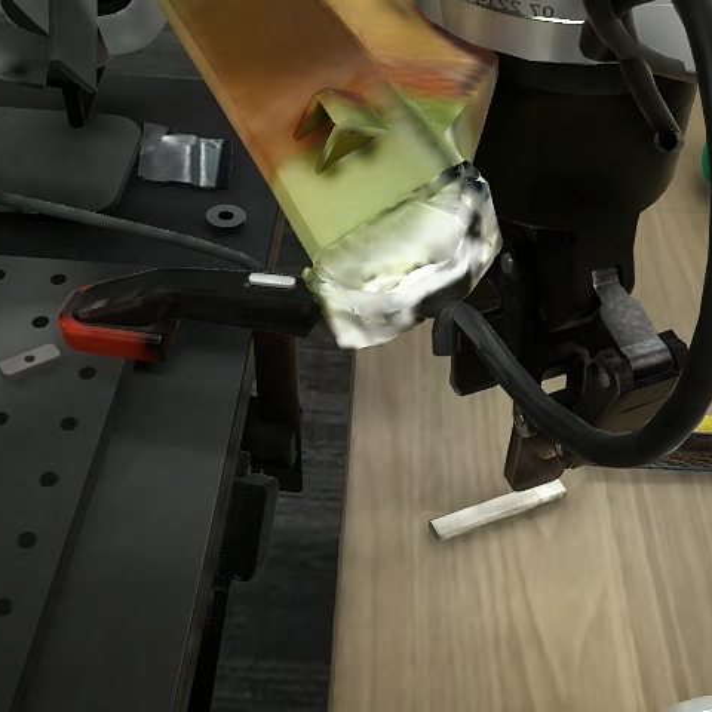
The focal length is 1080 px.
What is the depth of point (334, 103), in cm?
22.8
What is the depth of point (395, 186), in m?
0.216
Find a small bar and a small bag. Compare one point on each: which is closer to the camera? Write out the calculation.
Small bar: at (518, 505), depth ~ 44.5 cm
Small bag: at (214, 165), depth ~ 51.8 cm
Compare the depths: 44.5 < 51.8
Closer: small bar
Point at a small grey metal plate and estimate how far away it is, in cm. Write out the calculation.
Pixel: (17, 365)
Opposite edges: (1, 373), (60, 351)
Size in the image = sqrt((60 - 1)**2 + (373 - 351)**2) = 63 px
Physical size ~ 2.2 cm
Distance from the camera = focal length * physical size / size in the image = 1080 * 2.2 / 63 = 37.7 cm
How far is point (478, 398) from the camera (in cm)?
49.4
